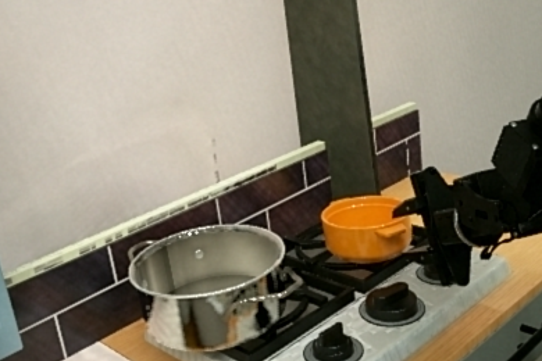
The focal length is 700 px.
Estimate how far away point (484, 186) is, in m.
0.511
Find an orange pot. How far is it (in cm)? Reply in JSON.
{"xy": [364, 218], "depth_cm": 76.8}
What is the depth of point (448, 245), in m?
0.583
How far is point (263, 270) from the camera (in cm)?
68.5
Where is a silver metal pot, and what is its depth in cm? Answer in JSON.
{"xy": [239, 276], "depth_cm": 70.0}
